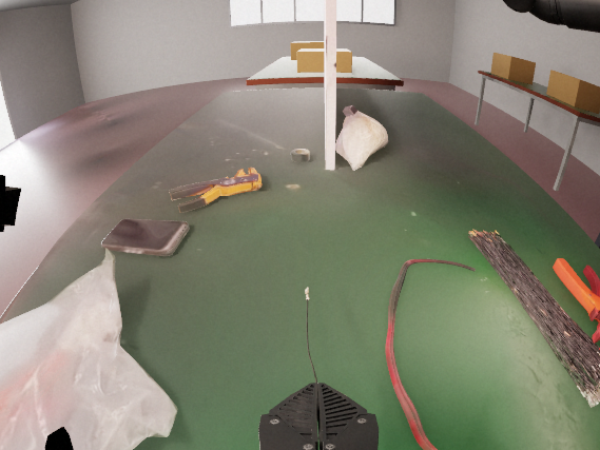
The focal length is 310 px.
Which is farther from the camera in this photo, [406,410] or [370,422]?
[406,410]

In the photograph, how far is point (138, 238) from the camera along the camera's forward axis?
44.2 centimetres

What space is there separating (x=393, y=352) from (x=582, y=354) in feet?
0.770

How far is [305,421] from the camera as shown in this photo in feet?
0.453

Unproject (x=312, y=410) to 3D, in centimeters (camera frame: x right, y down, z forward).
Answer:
(0.6, 10.0, 14.9)

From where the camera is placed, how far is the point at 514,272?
354 mm

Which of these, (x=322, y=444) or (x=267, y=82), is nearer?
(x=322, y=444)

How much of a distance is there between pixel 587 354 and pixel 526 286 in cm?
12.7

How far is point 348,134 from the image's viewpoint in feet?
2.095

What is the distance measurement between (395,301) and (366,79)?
5.839ft

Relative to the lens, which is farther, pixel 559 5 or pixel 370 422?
pixel 559 5

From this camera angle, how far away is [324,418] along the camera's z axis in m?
0.140

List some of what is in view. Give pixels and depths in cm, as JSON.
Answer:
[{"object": "black phone", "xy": [138, 239], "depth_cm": 44.0}, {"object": "yellow wire stripper", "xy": [192, 190], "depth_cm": 56.6}]

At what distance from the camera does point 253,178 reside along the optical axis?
560 mm

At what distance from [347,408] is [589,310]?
0.381 metres

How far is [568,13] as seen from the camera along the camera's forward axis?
292 millimetres

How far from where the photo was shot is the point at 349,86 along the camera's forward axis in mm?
1873

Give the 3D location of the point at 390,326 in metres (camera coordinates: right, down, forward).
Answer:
(0.095, 0.107, 0.311)
